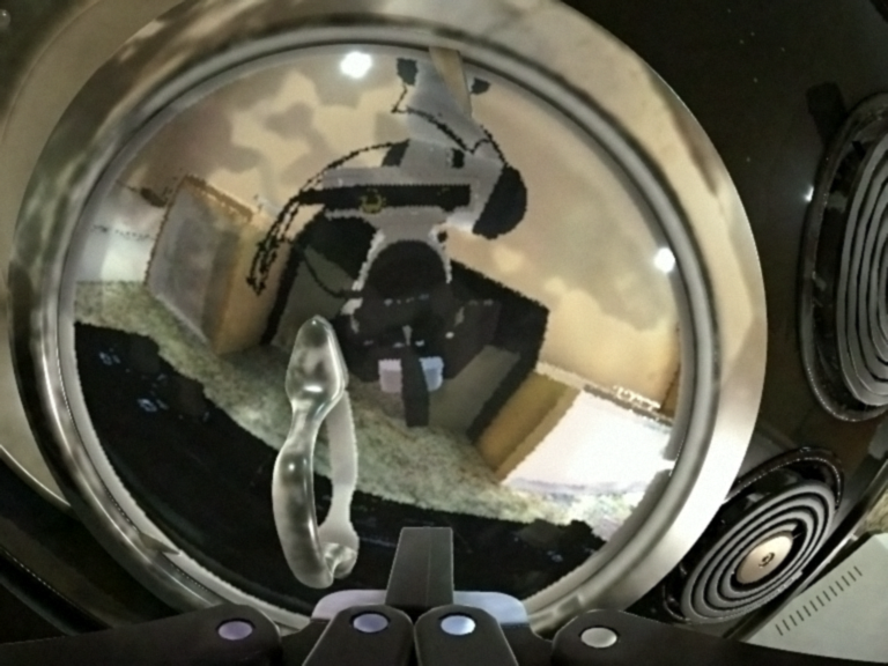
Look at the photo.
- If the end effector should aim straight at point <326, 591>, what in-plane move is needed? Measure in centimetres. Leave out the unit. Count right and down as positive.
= -5, +5
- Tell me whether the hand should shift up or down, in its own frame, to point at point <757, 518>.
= down
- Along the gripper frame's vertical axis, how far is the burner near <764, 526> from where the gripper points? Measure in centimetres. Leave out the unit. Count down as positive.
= +7
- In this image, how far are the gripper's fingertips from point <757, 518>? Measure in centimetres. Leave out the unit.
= 26
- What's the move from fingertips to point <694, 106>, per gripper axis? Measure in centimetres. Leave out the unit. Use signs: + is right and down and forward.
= +12, -16, +7
